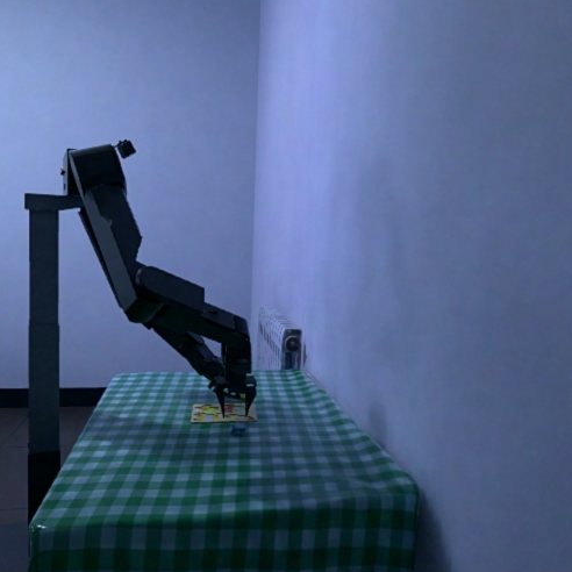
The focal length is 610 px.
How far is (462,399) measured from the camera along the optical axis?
3.466ft

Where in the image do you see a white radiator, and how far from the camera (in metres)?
(270,352), 2.776 metres

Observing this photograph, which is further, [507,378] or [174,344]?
[174,344]

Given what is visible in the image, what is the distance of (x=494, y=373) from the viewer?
94.6 centimetres

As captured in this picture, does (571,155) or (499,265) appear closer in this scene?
(571,155)

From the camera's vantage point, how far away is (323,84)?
7.283ft

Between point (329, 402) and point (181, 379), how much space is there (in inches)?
23.59

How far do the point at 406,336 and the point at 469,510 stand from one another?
16.55 inches

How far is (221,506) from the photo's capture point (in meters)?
1.163

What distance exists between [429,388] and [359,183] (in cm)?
73.0

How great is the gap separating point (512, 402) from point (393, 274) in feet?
1.901

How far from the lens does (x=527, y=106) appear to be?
873 mm

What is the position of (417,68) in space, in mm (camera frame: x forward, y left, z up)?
(1307, -286, 470)

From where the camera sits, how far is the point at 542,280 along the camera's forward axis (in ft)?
2.699

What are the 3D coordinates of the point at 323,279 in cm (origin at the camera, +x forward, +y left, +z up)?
(214.7, -13.6, 2.2)

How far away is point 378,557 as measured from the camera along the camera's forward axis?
3.874 feet

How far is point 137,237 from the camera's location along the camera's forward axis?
1.460m

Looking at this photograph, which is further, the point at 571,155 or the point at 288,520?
the point at 288,520
